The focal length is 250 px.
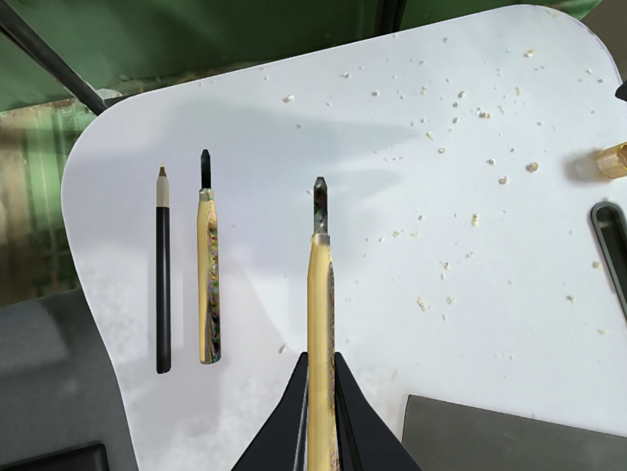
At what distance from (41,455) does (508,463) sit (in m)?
0.361

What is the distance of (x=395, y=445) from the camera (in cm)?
6.5

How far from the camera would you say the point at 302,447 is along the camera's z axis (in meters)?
0.093

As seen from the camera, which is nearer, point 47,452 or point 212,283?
point 212,283

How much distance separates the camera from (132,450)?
0.219 metres

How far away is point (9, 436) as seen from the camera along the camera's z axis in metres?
0.215

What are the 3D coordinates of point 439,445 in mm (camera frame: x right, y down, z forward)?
(79, 133, 158)

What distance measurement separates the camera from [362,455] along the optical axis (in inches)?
2.43

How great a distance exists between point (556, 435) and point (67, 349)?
0.377 m

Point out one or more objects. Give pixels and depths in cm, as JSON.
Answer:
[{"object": "tan carving chisel", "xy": [211, 265], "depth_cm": 15.9}, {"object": "gold ring", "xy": [610, 165], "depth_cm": 16.8}, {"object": "black metal furniture", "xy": [4, 15], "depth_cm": 24.0}]

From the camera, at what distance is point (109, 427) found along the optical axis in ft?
0.712

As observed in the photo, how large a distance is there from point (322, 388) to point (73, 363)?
0.247 meters

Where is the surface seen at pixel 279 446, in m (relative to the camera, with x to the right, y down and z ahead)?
(-0.009, 0.054, 0.064)

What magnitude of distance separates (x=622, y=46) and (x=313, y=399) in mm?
645

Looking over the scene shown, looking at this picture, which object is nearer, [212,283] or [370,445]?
[370,445]

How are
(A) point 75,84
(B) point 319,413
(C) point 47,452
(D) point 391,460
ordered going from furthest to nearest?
(A) point 75,84 > (C) point 47,452 > (B) point 319,413 > (D) point 391,460

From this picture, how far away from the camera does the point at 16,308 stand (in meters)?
0.241

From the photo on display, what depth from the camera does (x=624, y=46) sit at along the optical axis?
0.374 m
